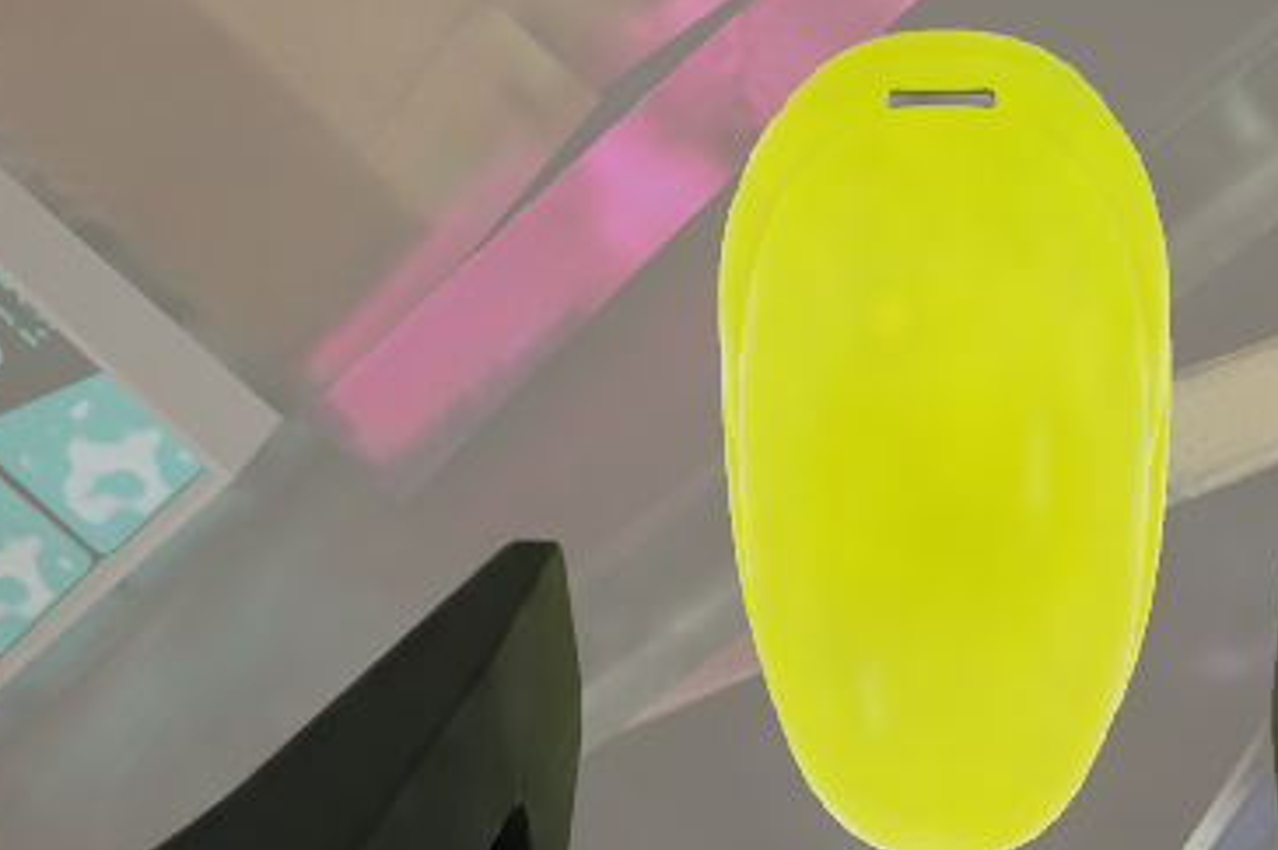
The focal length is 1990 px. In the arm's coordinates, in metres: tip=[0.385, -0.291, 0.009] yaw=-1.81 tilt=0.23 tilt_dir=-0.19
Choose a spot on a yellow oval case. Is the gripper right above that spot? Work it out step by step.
Yellow oval case: pixel (954, 204)
Going straight down, the gripper lands at: (927, 574)
Gap right in the image ≈ 0.002 m
Gap up in the image ≈ 0.022 m
Image right, in the arm's axes = (cos(yaw), sin(yaw)) = (cos(-1.81), sin(-1.81)) = (-0.237, -0.972)
Image up, in the arm's axes = (-sin(yaw), cos(yaw)) = (0.972, -0.237)
Move = gap right · image right + gap up · image up = 0.002 · (-0.237, -0.972) + 0.022 · (0.972, -0.237) = (0.021, -0.007) m
Target = tip + move = (0.385, -0.291) + (0.021, -0.007) = (0.406, -0.298) m
Distance to move = √(0.021² + (-0.007)²) = 0.022 m
Lined up (within 0.02 m)? 0.022 ≥ 0.02, so no
